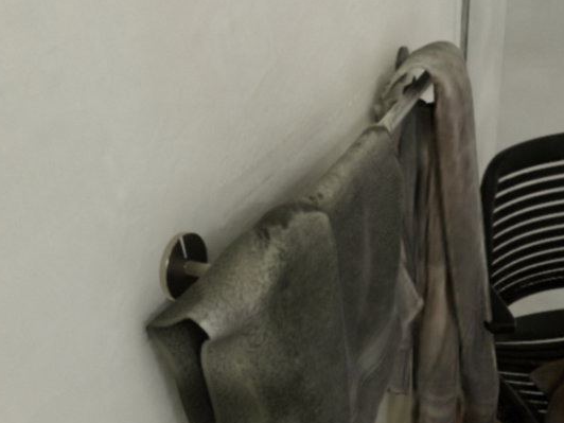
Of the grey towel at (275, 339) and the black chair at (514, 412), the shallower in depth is the grey towel.
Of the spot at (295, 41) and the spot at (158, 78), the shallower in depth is the spot at (158, 78).
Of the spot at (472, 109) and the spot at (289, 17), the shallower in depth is the spot at (289, 17).
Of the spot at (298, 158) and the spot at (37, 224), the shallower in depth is the spot at (37, 224).
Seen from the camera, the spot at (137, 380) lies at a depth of 416 mm.
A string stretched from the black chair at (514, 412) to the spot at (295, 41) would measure 826 mm.
